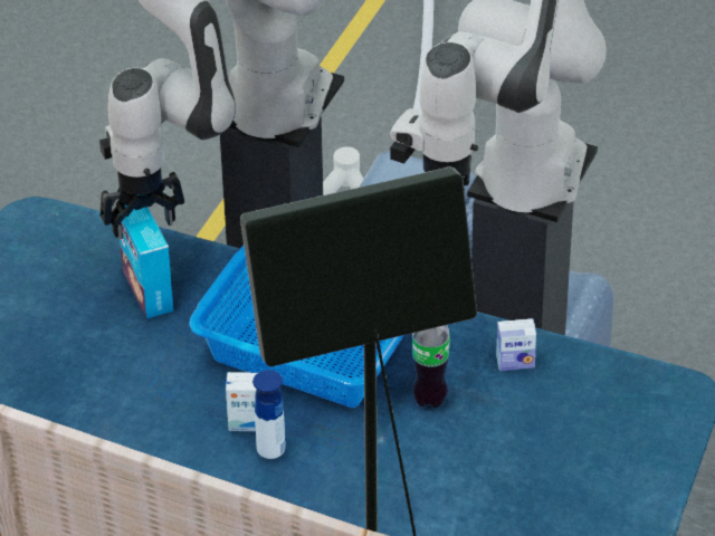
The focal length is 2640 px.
**What's the distance to the white bottle at (266, 424) from the camera position in meters? Just the number.**
4.39

**What distance separates the blue cookie box at (136, 248) from the camera in meters? Just the number.**
4.60

**how far away is the spot at pixel (554, 183) from the camera in this shot
Give it in meters. Just the number.**
4.62

**Find the distance between the drink bottle at (431, 383) and the camera. Give it in meters. Just the number.**
4.49

**Checking: how far is the spot at pixel (522, 26) from my camera right now in meters? Just the number.**
4.41

**In this picture, how far from the camera is the spot at pixel (544, 178) in meters? Just the number.**
4.60

